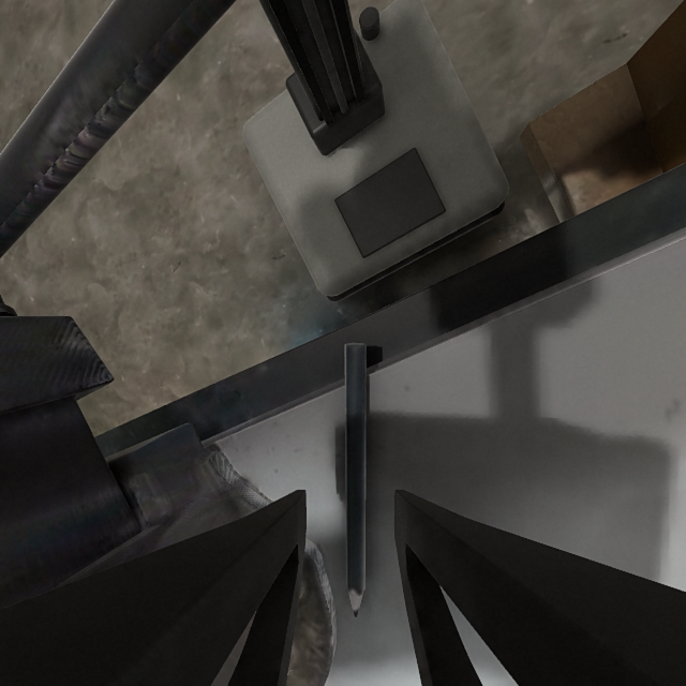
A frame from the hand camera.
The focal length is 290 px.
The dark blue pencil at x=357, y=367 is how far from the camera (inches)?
About 3.8 inches from the camera.
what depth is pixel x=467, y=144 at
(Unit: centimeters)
It's roughly 58.2 centimeters from the lens.
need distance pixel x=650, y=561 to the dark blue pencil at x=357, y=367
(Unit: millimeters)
About 112 millimeters, straight-line.
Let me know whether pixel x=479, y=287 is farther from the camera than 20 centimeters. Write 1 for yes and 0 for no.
0
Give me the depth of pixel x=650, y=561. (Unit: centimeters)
9.2 centimeters.
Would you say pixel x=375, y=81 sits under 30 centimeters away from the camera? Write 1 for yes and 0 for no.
0
